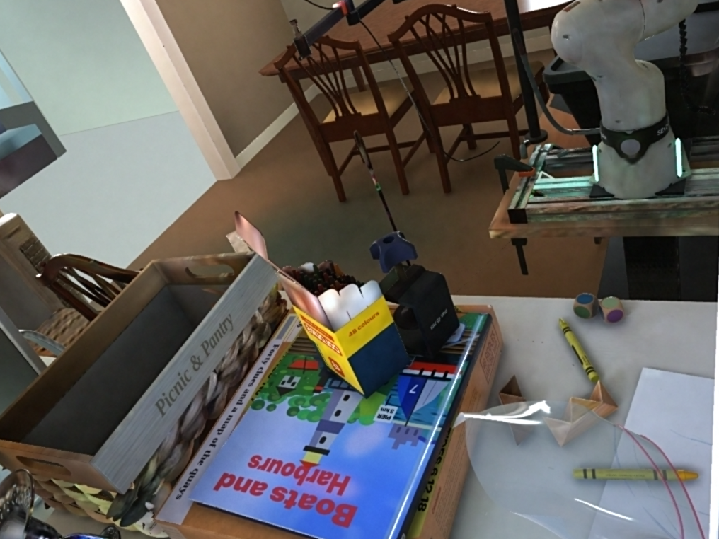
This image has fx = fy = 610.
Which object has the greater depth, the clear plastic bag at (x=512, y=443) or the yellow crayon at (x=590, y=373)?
The yellow crayon.
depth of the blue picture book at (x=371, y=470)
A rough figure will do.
Approx. 19in.
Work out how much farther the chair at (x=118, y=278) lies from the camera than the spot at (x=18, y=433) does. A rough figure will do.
Approx. 39in.
